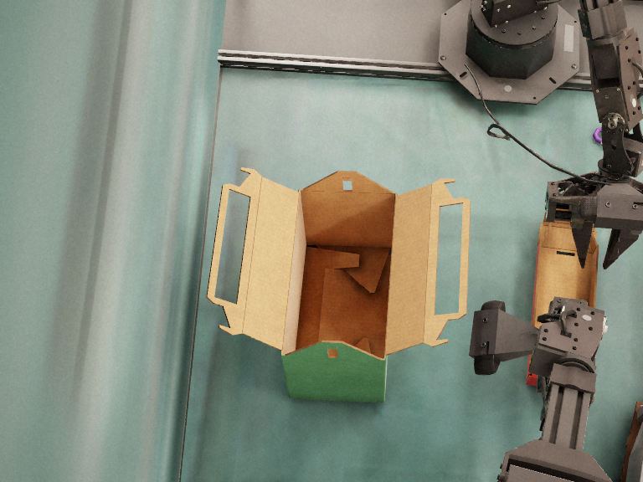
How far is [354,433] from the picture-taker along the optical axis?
1.502 metres

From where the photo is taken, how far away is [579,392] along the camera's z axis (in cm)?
120.0

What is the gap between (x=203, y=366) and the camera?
1550mm

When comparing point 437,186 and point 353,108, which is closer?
point 437,186

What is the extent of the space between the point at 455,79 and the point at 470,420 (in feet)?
1.695

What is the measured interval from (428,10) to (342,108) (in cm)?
21.7

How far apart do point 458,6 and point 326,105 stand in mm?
251

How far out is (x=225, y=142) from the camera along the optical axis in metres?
1.699

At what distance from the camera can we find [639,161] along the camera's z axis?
1.423 m

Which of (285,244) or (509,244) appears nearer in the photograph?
(285,244)

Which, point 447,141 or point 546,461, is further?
point 447,141

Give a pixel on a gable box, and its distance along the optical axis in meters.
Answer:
(290,287), 1.425 meters

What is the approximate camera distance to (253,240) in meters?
1.401

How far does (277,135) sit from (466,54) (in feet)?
0.989

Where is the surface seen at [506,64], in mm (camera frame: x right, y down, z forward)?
(264, -250, 1664)

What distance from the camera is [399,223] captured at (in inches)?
56.78

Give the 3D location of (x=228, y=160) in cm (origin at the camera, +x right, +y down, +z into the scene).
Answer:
(-13.3, -11.6, 168.6)

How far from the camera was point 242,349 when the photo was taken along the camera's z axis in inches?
61.35
